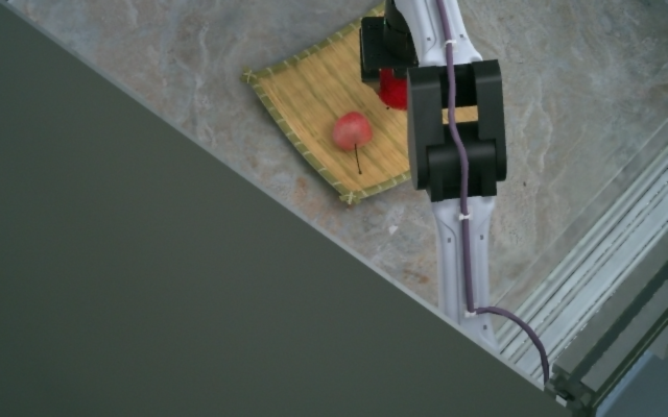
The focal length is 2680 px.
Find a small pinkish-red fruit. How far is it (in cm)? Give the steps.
Pixel: (350, 126)
Edges: (345, 149), (371, 130)
Apparent size = sqrt((371 - 345)^2 + (149 - 130)^2) = 32 px
Real size: about 3.6 cm
Distance = focal length * real size / apparent size = 2680 * 3.6 / 32 = 301.5 cm
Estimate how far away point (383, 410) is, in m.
2.046
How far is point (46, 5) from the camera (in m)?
3.146
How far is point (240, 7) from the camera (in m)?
3.149
